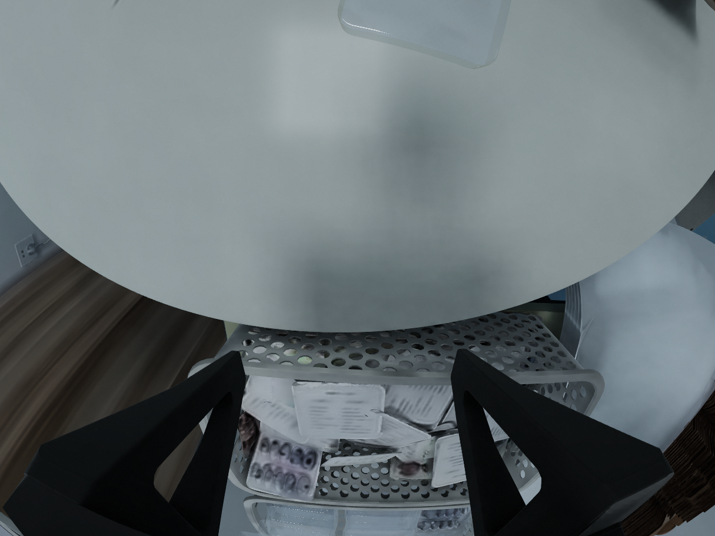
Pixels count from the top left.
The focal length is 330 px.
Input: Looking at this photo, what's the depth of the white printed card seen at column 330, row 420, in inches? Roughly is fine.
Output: 9
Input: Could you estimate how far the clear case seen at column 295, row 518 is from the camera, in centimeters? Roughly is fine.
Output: 26
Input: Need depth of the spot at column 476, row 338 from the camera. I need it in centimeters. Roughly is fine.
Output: 22
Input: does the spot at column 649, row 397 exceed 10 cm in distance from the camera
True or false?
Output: True
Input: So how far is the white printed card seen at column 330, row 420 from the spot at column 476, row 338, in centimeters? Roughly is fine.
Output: 12
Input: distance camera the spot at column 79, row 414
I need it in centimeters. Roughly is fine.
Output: 43
